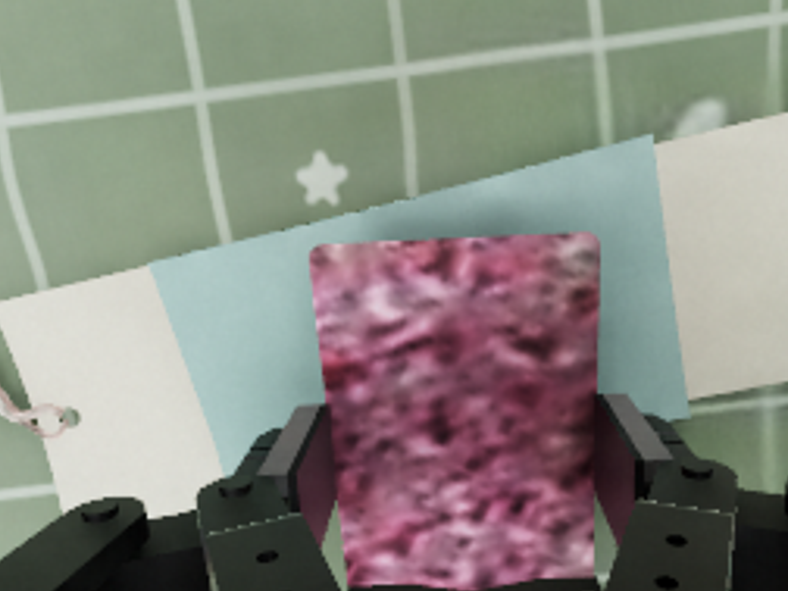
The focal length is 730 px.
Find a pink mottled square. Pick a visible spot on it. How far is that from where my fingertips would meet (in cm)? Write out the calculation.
Where the fingertips would meet: at (463, 448), depth ≈ 15.6 cm
Pink mottled square: at (486, 414), depth ≈ 15.5 cm
Forward = object depth − fingertip depth = 15.5 − 15.6 = -0.1 cm
Right of the fingertips ≈ 0.5 cm
Down from the fingertips ≈ -0.7 cm
Straight-line distance = √(forward² + right² + down²) = √((-0.1)² + 0.5² + (-0.7)²) = 0.9 cm
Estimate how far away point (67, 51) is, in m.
0.17
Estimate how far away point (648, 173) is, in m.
0.18
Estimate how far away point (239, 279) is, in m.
0.18
